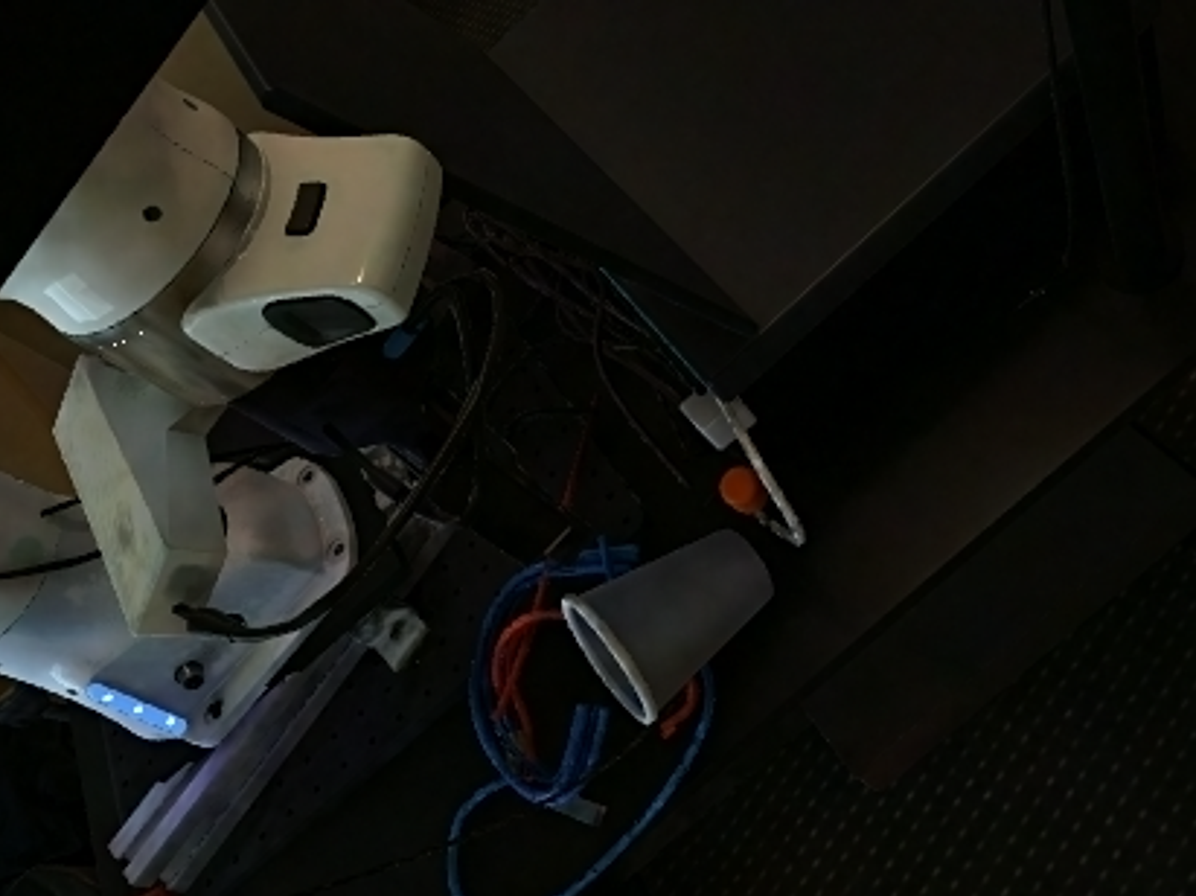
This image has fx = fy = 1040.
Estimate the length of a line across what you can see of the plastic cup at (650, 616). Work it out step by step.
True size ≈ 11.8 cm
Edge pixels: (597, 670), (734, 532)
Size in the image = √((734 − 597)² + (670 − 532)²) = 194 px
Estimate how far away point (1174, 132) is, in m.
0.64
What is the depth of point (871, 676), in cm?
112.3
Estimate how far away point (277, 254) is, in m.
0.32
